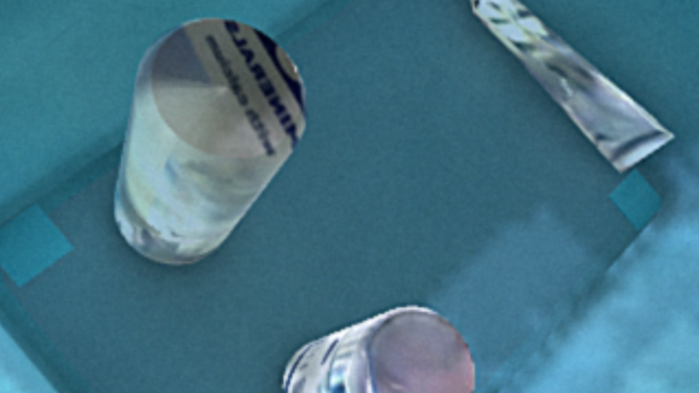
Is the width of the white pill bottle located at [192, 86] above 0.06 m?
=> No.
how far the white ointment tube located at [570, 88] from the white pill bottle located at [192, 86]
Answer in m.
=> 0.202
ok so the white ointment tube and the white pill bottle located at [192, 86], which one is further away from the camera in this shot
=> white ointment tube
